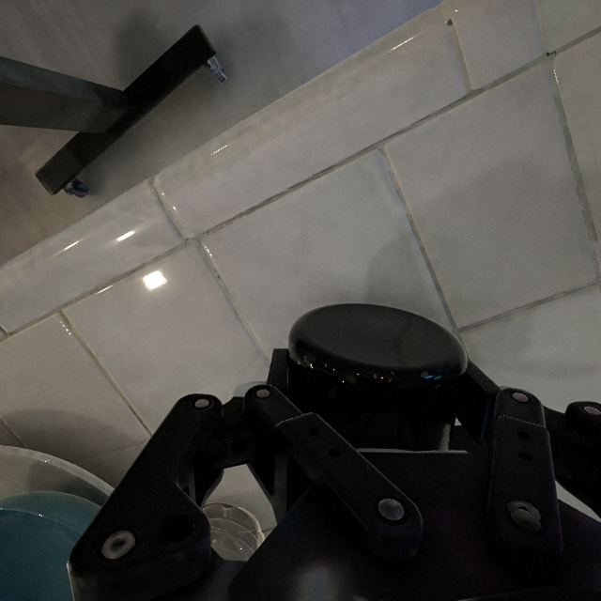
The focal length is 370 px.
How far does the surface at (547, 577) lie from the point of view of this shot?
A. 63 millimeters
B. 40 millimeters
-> A.
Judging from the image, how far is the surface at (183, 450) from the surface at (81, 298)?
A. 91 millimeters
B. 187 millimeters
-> B.
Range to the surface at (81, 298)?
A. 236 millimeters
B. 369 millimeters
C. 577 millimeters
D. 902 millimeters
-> A.
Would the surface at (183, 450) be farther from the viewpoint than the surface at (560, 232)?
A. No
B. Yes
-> A.
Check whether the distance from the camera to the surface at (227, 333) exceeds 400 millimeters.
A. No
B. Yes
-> A.
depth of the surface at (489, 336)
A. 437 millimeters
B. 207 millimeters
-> B.
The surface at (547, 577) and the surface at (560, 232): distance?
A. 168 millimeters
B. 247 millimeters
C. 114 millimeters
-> A.
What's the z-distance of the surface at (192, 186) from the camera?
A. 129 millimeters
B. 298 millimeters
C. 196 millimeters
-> C.
